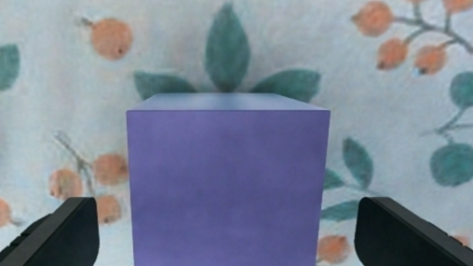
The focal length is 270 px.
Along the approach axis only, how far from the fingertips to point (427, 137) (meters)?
Roughly 0.076 meters ahead of the tips.
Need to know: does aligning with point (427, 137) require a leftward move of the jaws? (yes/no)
no
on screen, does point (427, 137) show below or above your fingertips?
In the image, point (427, 137) is above the fingertips.
